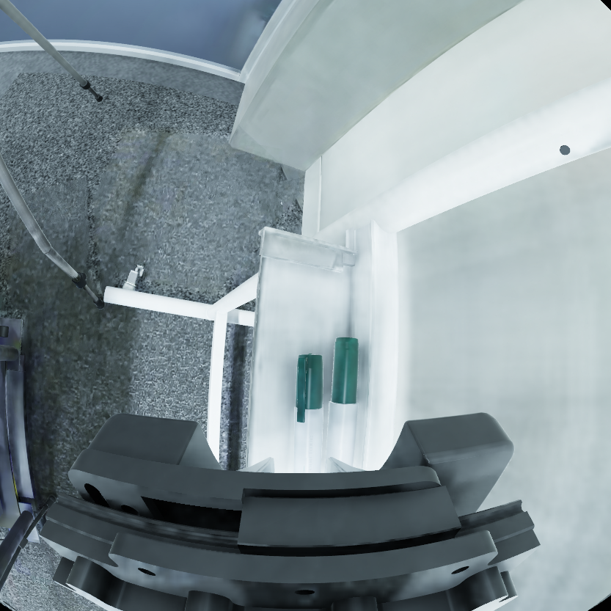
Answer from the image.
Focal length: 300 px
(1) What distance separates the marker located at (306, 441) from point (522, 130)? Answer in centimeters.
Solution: 20.6 cm
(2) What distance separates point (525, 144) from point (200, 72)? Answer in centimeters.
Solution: 127.5 cm
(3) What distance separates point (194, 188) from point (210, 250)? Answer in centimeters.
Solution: 21.2 cm
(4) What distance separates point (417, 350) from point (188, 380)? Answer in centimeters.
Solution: 58.1 cm
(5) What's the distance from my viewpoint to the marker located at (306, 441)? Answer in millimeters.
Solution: 165 mm
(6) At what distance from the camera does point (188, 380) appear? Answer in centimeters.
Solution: 75.4 cm
